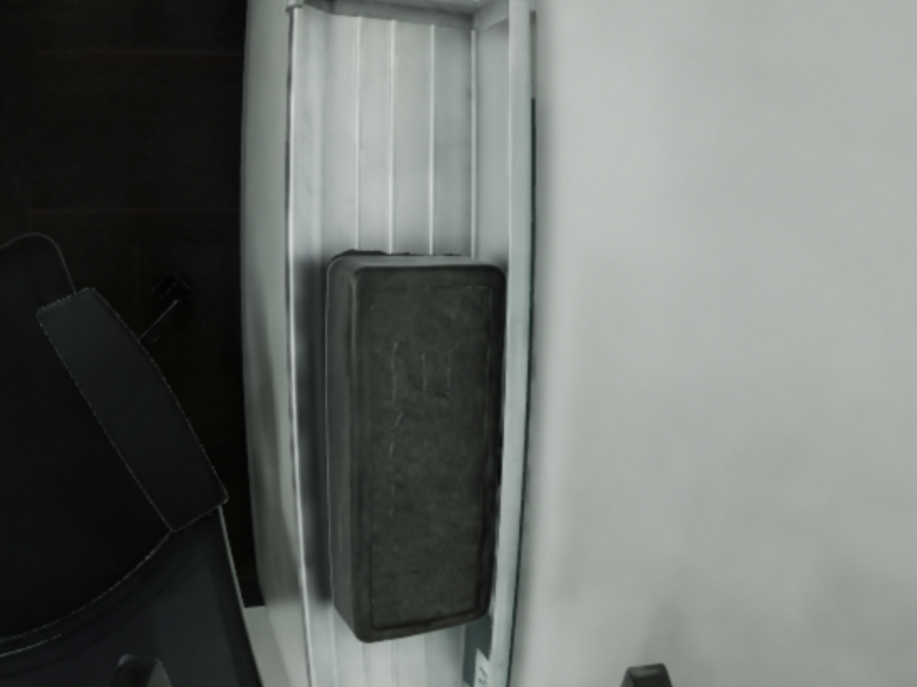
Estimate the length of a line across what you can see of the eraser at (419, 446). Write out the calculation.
Actual size: about 5.4 cm
Edge pixels: (327, 446), (498, 446)
Size in pixels = 498 - 327 = 171 px
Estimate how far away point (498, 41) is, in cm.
20.3
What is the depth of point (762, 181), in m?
0.114
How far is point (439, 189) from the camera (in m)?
0.217
